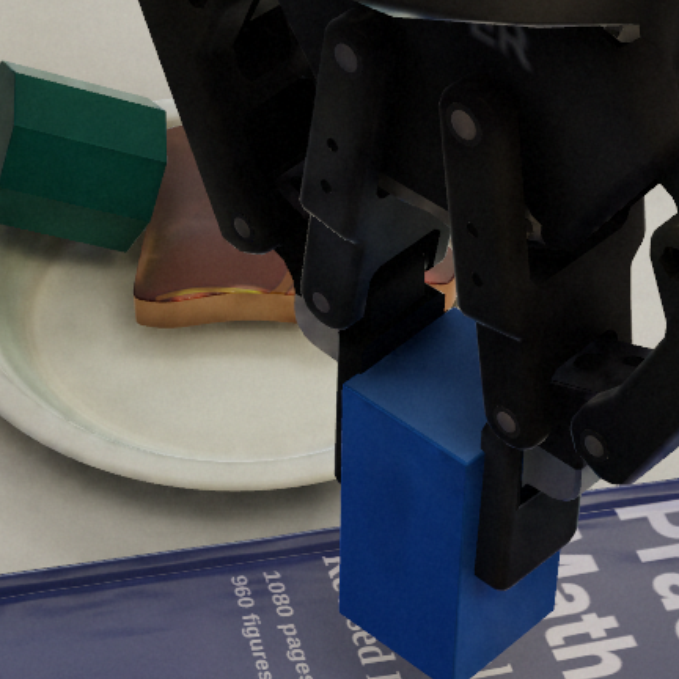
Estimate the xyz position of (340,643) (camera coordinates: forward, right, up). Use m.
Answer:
(0.500, 0.000, -0.061)

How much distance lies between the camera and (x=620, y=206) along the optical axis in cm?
37.3

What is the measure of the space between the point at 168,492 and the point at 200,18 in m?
0.201

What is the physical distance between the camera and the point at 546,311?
392 mm

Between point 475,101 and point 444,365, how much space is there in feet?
0.259

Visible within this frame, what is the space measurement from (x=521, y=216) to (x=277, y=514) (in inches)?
8.66

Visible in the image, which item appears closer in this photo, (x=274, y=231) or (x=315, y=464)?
(x=274, y=231)

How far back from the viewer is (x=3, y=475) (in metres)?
0.594

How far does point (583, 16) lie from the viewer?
1.122 feet

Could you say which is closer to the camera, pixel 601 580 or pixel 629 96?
pixel 629 96

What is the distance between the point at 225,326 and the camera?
24.81 inches

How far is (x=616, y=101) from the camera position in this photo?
0.355 metres

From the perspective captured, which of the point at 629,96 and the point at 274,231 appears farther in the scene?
the point at 274,231

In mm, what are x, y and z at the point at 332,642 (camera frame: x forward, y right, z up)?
(501, -1, -61)

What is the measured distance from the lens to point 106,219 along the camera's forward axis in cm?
62.7

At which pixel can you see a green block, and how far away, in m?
(98, 167), 0.620 m

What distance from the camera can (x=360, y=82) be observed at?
0.383 m

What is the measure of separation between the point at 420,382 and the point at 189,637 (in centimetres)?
9.9
